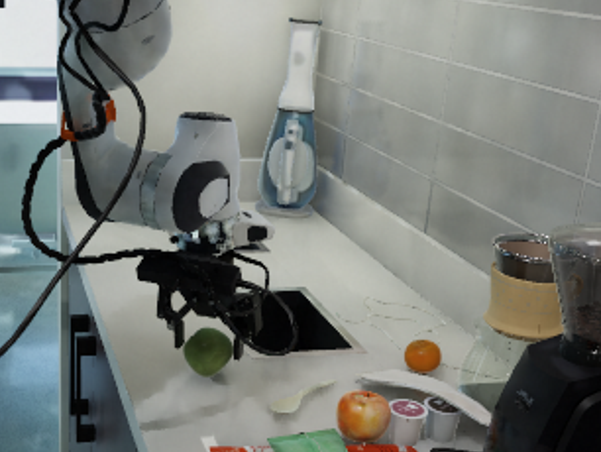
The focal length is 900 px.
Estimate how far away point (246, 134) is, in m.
2.16
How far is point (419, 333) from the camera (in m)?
1.47
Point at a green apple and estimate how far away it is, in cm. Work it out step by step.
Position in the image: (203, 354)
Endpoints: (190, 368), (224, 334)
Span in the image = √((224 − 190)² + (368 − 334)²) = 48 px
Actual span ≈ 6.8 cm
Distance = focal length × actual span ÷ span in the image = 900 × 6.8 ÷ 48 = 127.5 cm
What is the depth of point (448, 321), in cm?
153.3
